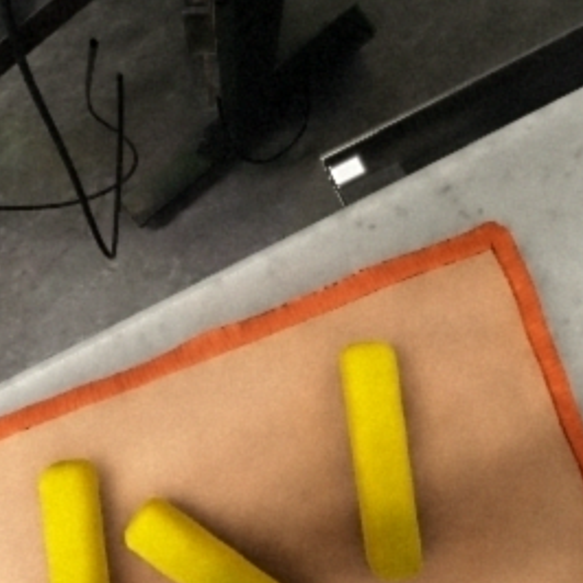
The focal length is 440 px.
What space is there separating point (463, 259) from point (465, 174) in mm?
21

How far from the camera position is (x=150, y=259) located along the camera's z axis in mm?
951

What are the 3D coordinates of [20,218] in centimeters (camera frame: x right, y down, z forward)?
(-61.3, -15.4, 91.8)

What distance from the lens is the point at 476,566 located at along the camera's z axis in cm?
10.8

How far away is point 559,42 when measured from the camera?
188mm

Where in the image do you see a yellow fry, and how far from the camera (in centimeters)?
(373,472), 9.4 centimeters

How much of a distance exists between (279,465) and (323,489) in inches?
0.50

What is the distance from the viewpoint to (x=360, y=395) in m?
0.095

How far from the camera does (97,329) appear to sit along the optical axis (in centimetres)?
92.9

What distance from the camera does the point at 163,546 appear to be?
3.44 inches

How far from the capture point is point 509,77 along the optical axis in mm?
185

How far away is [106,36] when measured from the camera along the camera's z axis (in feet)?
3.147

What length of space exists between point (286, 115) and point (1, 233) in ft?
2.230

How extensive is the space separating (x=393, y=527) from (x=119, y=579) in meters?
0.065

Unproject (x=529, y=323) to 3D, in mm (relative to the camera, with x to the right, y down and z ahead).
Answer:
(52, 9, 109)
